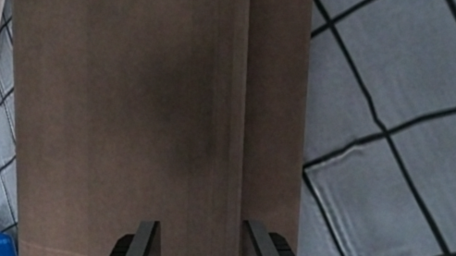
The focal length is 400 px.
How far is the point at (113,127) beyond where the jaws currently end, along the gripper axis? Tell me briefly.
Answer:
Approximately 9.9cm.
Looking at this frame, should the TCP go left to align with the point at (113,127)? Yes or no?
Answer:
yes
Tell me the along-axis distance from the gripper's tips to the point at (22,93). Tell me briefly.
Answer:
Roughly 13.3cm.
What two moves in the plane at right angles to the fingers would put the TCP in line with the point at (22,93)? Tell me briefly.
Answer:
Just 11.9cm left and 5.2cm up.
